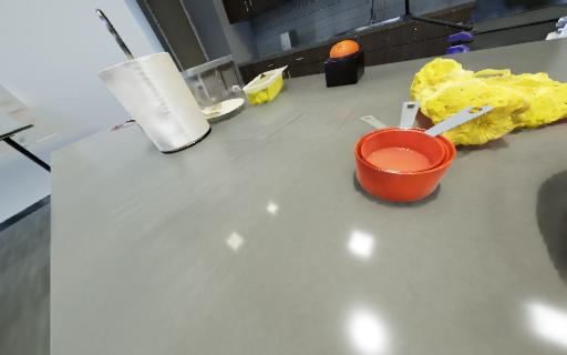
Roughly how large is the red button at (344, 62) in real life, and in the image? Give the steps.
Actual span ≈ 12.5 cm
Opposite edges: (324, 65), (364, 60)
Span in pixels = √((364 − 324)² + (65 − 60)²) = 40 px
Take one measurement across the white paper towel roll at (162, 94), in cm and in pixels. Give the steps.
Actual span ≈ 15.9 cm
Opposite edges: (132, 117), (183, 80)
Span in pixels = √((183 − 132)² + (117 − 80)²) = 63 px
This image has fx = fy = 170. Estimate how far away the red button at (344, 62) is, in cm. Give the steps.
Depth = focal length × actual span / span in pixels = 170 × 12.5 / 40 = 53.1 cm
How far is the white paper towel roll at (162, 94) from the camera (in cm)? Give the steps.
Depth = focal length × actual span / span in pixels = 170 × 15.9 / 63 = 42.9 cm
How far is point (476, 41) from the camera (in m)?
0.77
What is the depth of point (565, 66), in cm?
31.2
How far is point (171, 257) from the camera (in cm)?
21.5
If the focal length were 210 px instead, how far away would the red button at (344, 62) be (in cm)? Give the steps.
Depth = focal length × actual span / span in pixels = 210 × 12.5 / 40 = 65.6 cm
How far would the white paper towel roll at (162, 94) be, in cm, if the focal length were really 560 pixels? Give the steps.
Depth = focal length × actual span / span in pixels = 560 × 15.9 / 63 = 141.3 cm
